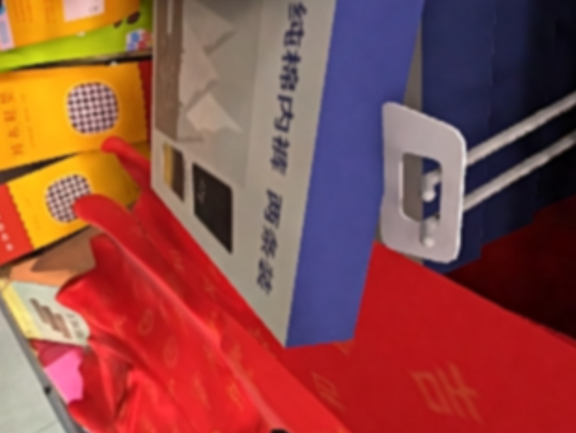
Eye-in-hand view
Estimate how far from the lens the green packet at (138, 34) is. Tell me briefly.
It's 529 millimetres away.
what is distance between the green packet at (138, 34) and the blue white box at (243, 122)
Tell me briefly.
422 millimetres or so.
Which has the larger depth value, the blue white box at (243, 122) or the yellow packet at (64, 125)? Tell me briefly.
The yellow packet, by depth.
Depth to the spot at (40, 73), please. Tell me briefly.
Somewhere near 486 millimetres.
